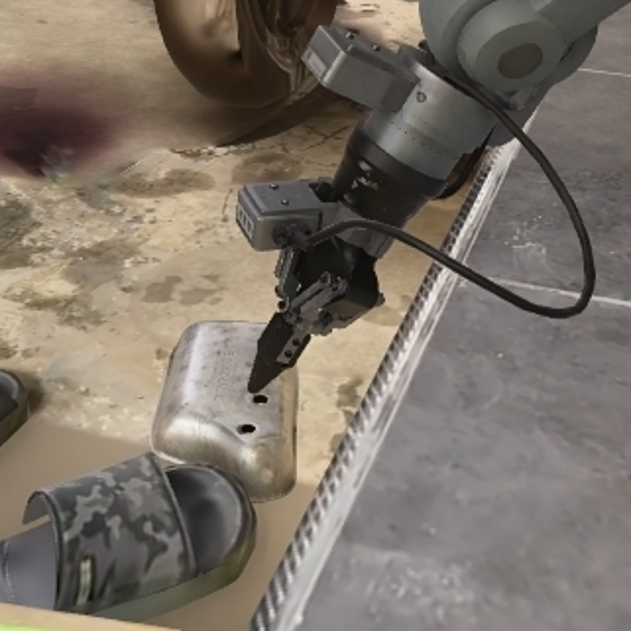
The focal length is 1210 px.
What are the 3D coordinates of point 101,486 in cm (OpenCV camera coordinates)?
(-13.8, 11.0, 77.2)

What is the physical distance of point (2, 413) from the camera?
88.5cm

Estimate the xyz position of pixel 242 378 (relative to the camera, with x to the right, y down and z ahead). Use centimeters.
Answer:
(-5.5, 4.8, 91.8)

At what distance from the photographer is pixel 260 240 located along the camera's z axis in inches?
29.20

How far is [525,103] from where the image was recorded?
762mm

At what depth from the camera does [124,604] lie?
742 mm

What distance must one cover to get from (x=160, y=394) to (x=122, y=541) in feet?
0.746

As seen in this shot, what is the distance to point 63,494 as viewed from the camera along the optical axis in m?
0.757

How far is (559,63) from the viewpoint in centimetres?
74.0

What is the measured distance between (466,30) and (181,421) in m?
0.353

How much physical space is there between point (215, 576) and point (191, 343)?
24.4 cm

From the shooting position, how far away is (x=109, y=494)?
76.5 centimetres

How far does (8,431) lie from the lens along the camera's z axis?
90.4 centimetres

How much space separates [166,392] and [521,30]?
1.302ft

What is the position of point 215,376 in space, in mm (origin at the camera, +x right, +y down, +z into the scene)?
(-76, 46, 920)

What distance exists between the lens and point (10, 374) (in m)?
0.941

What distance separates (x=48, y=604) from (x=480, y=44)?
1.383 ft
